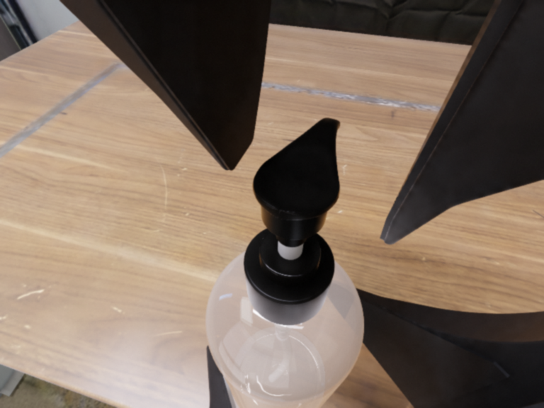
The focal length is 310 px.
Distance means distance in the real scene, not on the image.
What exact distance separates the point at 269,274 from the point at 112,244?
26.8 centimetres

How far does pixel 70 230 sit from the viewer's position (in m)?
0.319

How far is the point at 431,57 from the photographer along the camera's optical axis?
585 millimetres

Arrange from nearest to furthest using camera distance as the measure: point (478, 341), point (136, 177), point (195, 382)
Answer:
point (478, 341)
point (195, 382)
point (136, 177)

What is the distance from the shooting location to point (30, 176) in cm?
37.1

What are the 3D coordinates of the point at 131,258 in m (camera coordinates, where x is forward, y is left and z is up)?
(0.298, 0.137, -0.054)

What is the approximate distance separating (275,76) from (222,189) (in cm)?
28.1

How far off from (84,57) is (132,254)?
48.4cm

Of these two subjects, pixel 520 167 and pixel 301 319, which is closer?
pixel 520 167

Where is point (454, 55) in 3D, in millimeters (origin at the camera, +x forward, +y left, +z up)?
(592, -354, 288)

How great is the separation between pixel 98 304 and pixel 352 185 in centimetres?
28.7

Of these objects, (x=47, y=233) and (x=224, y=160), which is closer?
(x=224, y=160)

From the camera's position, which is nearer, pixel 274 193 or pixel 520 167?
pixel 520 167

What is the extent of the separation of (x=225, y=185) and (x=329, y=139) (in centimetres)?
28.9

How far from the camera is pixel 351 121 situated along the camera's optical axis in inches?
17.65

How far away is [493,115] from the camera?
0.025 meters

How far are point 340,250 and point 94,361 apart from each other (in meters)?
0.230

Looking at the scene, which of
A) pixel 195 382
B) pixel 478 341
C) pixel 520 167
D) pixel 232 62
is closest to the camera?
pixel 520 167

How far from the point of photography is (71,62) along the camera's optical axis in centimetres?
56.7

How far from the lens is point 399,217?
0.169 feet

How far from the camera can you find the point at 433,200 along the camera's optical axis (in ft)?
0.135

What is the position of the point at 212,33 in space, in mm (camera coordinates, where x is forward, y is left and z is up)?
(60, 12, 34)

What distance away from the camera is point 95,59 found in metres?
0.575
